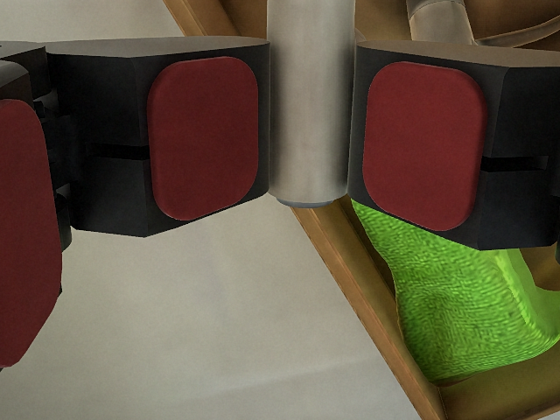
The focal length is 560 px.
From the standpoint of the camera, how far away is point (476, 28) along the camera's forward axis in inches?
9.49

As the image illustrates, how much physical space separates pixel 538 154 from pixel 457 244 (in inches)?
4.47

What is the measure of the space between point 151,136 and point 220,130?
0.02 metres

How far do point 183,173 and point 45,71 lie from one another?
3.3 cm

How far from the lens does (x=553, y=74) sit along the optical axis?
0.11 meters

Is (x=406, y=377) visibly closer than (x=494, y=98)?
No

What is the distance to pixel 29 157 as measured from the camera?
0.08 meters

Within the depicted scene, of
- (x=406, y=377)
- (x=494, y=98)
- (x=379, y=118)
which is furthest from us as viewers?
(x=406, y=377)

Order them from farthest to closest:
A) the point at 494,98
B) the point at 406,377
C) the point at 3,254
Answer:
the point at 406,377 > the point at 494,98 > the point at 3,254

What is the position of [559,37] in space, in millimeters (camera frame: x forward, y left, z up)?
(241, -120, 74)

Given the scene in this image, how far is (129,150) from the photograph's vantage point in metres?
0.12

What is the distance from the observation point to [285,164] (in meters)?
0.15

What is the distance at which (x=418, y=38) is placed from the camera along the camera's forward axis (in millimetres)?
218

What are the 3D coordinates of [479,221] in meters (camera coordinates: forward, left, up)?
(0.116, -0.041, -0.002)

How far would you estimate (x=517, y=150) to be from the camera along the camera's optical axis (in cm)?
11.0

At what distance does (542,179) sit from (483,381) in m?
0.18

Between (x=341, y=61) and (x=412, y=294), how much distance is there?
138mm

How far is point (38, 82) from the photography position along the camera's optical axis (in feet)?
0.35

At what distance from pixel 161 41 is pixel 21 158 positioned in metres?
0.06

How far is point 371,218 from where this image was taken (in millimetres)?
227

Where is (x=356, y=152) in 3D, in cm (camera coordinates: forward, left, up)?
(13.9, -1.9, 1.4)

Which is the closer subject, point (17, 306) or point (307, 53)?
point (17, 306)

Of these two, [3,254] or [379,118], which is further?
[379,118]
